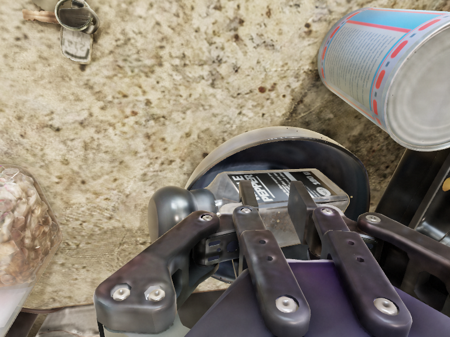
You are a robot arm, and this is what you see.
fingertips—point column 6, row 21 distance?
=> I estimate 24.6 centimetres.
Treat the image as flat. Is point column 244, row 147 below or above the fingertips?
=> Point column 244, row 147 appears above the fingertips in the image.
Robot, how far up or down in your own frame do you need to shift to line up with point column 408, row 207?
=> Looks like 3.0 centimetres down.
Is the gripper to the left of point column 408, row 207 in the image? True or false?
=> True.
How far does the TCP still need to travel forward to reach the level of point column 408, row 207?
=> Around 3.9 centimetres forward.
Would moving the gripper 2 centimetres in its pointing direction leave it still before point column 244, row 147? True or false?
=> True.
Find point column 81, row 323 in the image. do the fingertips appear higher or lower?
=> In the image, the fingertips appear higher than point column 81, row 323.
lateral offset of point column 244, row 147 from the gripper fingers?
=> For point column 244, row 147: 1.3 centimetres left.
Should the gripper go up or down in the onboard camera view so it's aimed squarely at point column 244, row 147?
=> Up, in the image.
